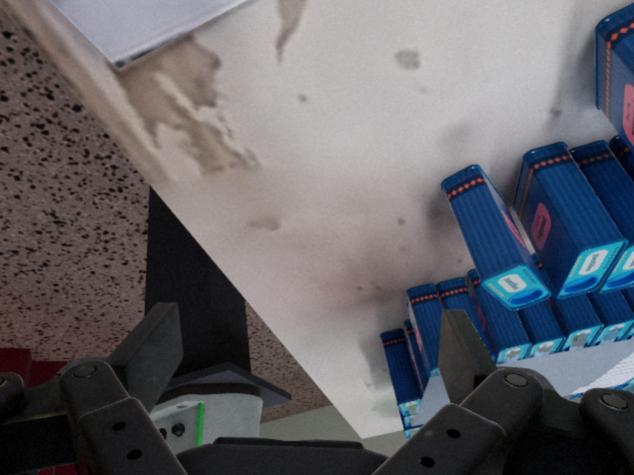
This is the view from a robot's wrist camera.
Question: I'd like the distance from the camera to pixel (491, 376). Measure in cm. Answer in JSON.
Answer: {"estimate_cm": 11}

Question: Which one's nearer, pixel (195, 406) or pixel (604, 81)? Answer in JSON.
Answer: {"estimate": "pixel (604, 81)"}

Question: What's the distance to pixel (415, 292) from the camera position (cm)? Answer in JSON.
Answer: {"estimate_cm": 53}

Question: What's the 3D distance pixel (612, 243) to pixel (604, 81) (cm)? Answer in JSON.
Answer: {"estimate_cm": 11}

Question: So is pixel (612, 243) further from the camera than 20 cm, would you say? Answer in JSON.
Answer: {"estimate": true}

